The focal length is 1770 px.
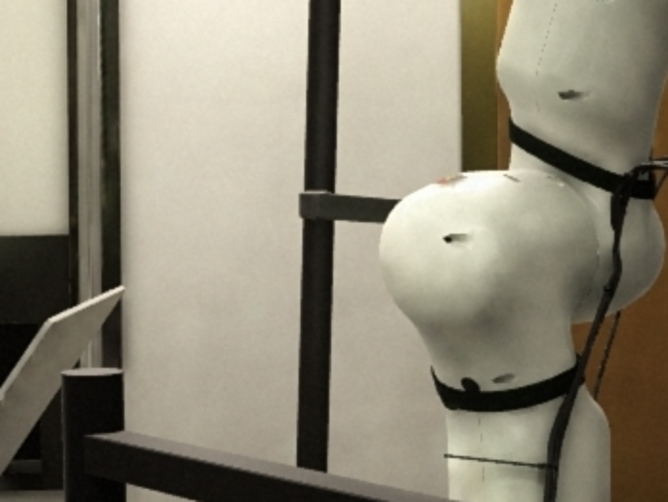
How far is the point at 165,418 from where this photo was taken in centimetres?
246.2

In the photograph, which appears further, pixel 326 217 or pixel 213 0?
pixel 213 0

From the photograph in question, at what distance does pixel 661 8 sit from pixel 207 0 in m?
1.367

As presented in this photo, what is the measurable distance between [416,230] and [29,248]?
1.382 metres

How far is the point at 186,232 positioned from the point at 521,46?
133.7 cm

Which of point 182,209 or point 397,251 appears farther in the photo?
point 182,209

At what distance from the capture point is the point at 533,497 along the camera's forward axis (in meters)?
1.177

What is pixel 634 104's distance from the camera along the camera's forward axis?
1.153m

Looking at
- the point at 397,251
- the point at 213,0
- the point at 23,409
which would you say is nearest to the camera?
the point at 397,251

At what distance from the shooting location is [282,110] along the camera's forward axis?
2451mm

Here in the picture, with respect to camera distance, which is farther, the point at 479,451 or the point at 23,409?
the point at 23,409

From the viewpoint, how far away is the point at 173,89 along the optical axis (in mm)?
2438

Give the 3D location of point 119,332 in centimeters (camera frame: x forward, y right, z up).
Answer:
(243.6, -29.7, -11.3)

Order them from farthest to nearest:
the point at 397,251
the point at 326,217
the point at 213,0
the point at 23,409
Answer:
1. the point at 213,0
2. the point at 326,217
3. the point at 23,409
4. the point at 397,251

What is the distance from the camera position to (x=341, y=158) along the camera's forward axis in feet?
8.075

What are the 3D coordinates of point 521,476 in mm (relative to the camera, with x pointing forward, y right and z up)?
(1177, 123, -148)

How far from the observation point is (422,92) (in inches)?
97.04

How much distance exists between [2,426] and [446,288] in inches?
13.33

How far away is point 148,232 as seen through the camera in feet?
8.027

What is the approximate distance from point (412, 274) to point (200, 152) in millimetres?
1348

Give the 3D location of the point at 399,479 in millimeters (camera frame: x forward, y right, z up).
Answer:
(2492, 91, -320)

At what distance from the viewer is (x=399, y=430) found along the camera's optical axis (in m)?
2.488

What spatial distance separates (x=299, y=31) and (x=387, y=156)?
212mm
